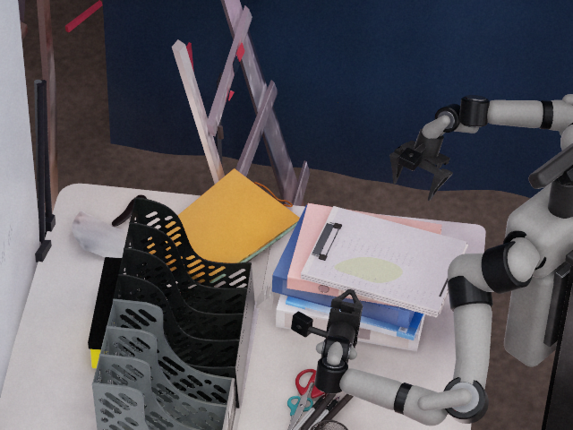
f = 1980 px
Work out how far pixel (392, 390) is from the camera's viewpoint. Use metres. A rough figure will do. Reply in plain English.
The depth of pixel (392, 390) is 4.0 m.
Is the clipboard @ (356, 238) less than 7 m out from the lens?
Yes.
how far away is the black file organizer @ (209, 336) from the camera in this shot
Use metres. A rough figure will do. Reply in plain English.
The black file organizer @ (209, 336) lies at roughly 4.5 m from the camera.
the depth at pixel (195, 298) in metres? A rough figure will do. Reply in plain English.
The camera depth at pixel (195, 298) is 4.6 m.
how far apart the clipboard @ (356, 238) and the black file organizer @ (209, 336)
Use metres. A rough figure will do. Reply in plain English.
The direct distance between the clipboard @ (356, 238) and the black file organizer @ (209, 336) works out to 0.4 m.
